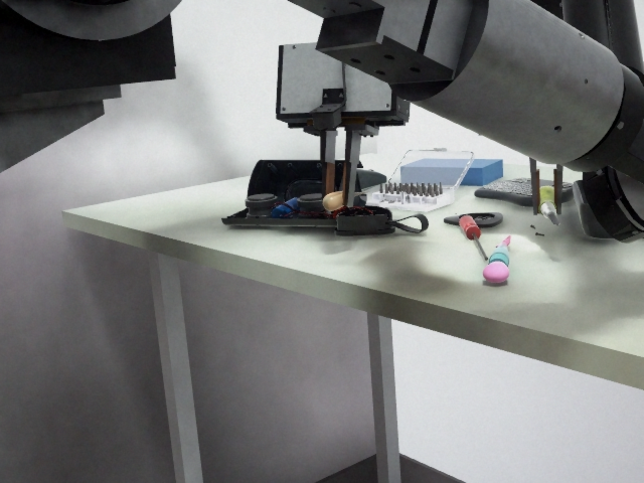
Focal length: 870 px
I'd like the distance from the camera to the spot at pixel (231, 219). I need it in centimeters. -> I'd say 114.0 cm.
Which is the closer of the two, the black mini keyboard at pixel (522, 185) or the spot at pixel (334, 107)? -> The spot at pixel (334, 107) is closer to the camera.
If you measured straight from the red screwdriver at pixel (467, 221) to the spot at pixel (634, 99) with a ruler, what would you get? I need it in centimeters. -> Best guess: 46.2 cm.
Is the black end cap at pixel (380, 225) or is the spot at pixel (634, 99) the farther one from the camera? -> The black end cap at pixel (380, 225).
What's the camera depth reading for the red screwdriver at pixel (467, 221)? I need it in centimeters. -> I'd estimate 101.6 cm.
Can you tell me which is farther away, the spot at pixel (12, 347) or the spot at pixel (255, 422)? -> The spot at pixel (255, 422) is the farther one.
What depth would a depth sensor at the camera report for the spot at pixel (359, 84)? I need it in centimeters. -> Close to 92.2 cm.
